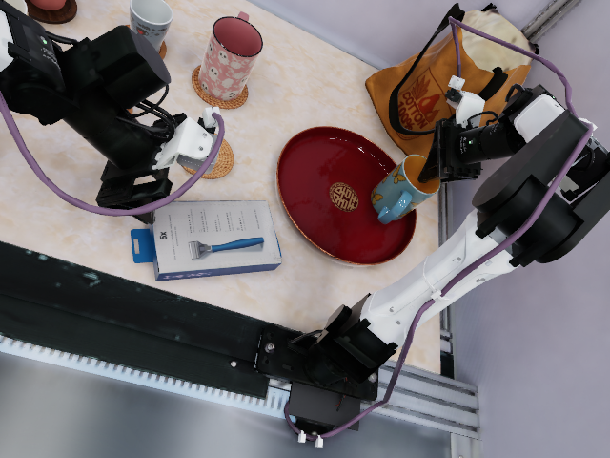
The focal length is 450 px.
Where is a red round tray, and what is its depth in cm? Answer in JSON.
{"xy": [307, 179], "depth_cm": 84.8}
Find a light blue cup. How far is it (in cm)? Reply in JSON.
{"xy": [384, 197], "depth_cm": 85.4}
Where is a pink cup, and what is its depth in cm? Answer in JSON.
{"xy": [223, 65], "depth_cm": 76.2}
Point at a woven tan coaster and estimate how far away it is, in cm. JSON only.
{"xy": [235, 101], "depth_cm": 85.3}
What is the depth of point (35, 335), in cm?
55.4
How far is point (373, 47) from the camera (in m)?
1.10
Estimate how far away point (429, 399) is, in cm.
76.9
